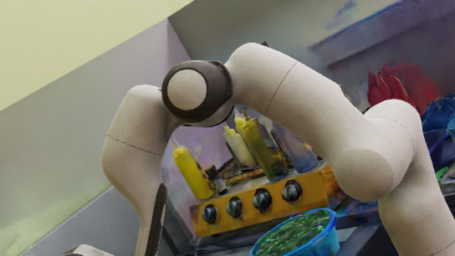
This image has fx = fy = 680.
Q: The yellow squeeze bottle at (203,188), length end to end, in centimeters?
A: 22 cm
Q: From this photo, how wide is the yellow squeeze bottle at (203,188), in centimeters?
A: 6 cm
Q: Depth reading at the squeeze bottle at (237,142), in centimeters?
A: 208 cm
